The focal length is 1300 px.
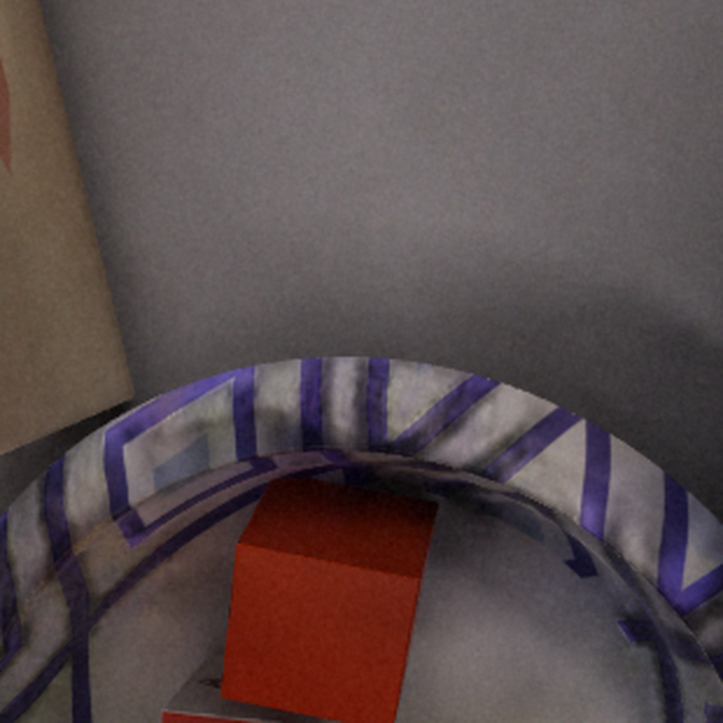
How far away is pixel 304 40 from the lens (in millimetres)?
226

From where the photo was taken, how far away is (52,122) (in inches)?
8.86

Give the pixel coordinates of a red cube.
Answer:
[355, 640]

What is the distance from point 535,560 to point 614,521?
4.1 cm

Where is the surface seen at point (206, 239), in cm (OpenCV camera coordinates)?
(-2.7, -2.0, 23.2)

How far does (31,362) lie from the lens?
0.196 metres

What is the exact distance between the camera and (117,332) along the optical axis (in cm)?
23.4

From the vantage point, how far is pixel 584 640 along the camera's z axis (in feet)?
0.742

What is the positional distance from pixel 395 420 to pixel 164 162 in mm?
71

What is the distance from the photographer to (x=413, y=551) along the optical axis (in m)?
0.203

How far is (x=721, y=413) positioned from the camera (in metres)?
0.221

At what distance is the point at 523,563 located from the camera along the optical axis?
22.6cm

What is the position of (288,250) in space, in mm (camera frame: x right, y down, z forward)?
(-13, -18, 230)
